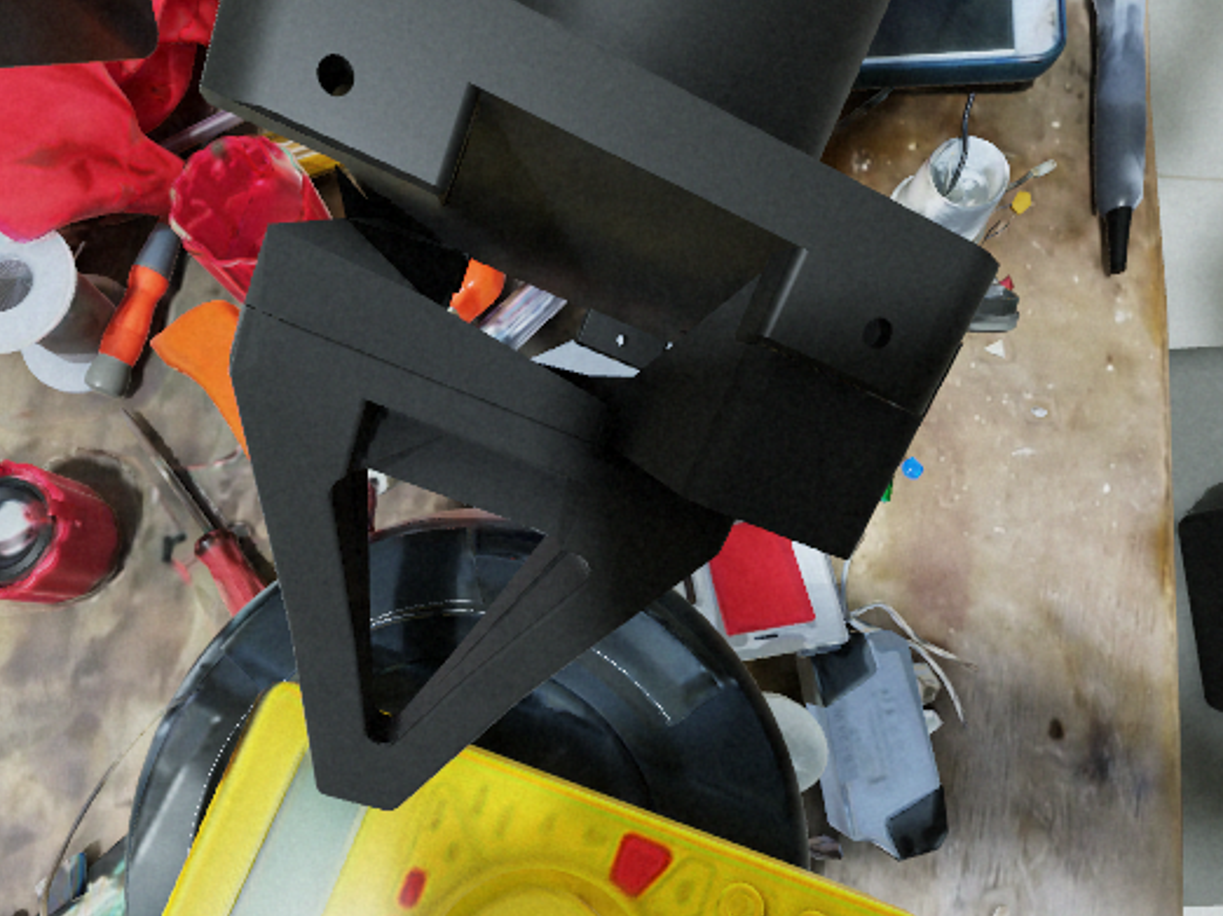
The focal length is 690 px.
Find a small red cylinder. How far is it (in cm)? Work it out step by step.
Location: (41, 511)
Endpoints: (4, 599), (32, 464)
Span in pixels = sqrt((32 - 4)**2 + (599 - 464)**2) = 138 px
Actual span ~ 4.9 cm
Depth = focal length * actual span / span in pixels = 690 * 4.9 / 138 = 24.5 cm
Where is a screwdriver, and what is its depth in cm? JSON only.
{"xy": [104, 371], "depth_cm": 27.3}
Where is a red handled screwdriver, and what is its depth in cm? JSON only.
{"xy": [247, 584], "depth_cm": 25.9}
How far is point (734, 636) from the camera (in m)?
0.244
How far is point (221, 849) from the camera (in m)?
0.123
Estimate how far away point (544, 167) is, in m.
0.061
